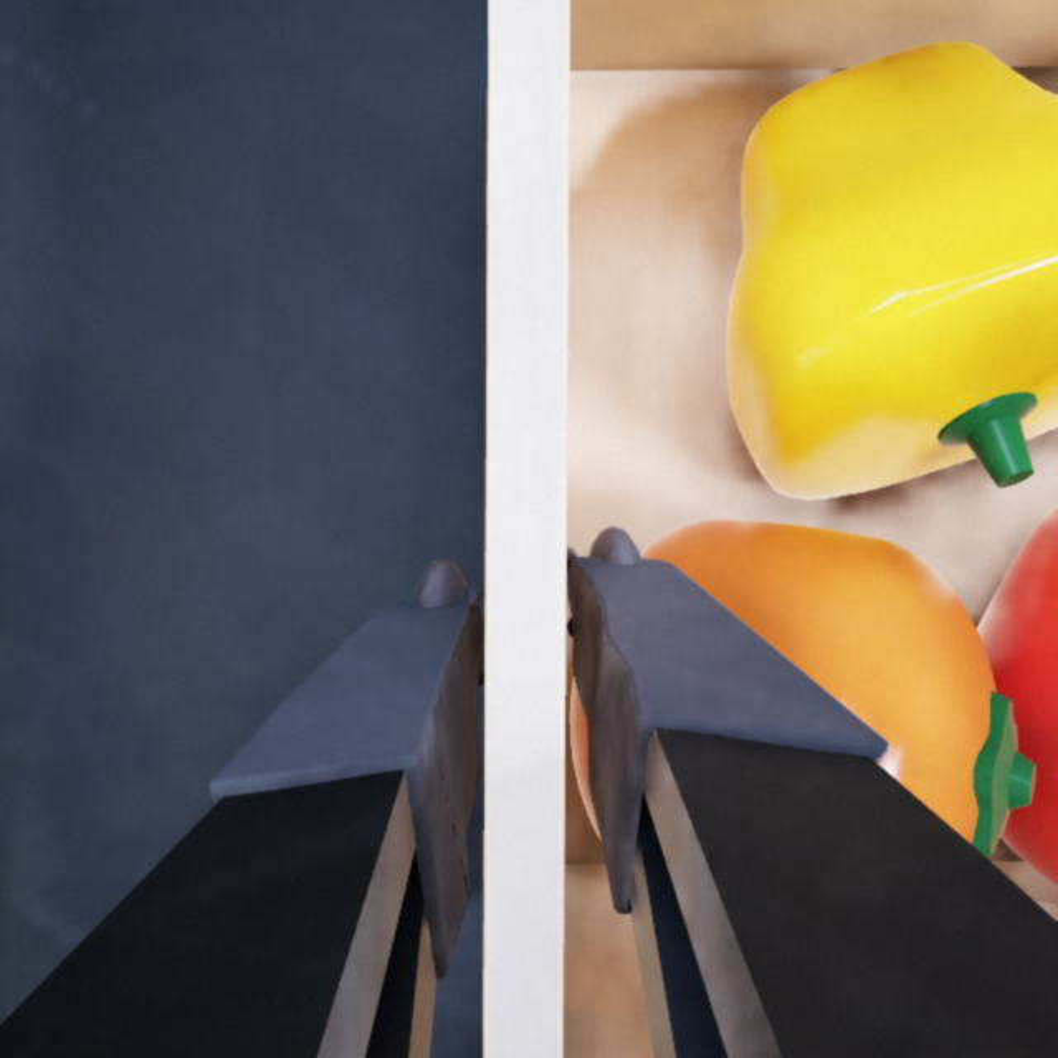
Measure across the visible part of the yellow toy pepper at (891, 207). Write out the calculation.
Real span ≈ 4.7 cm
Edges: (891, 52), (891, 484)
Span in pixels = 484 - 52 = 432 px
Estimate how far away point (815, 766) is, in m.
0.07
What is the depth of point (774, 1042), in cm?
5.6
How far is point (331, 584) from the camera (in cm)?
18.2
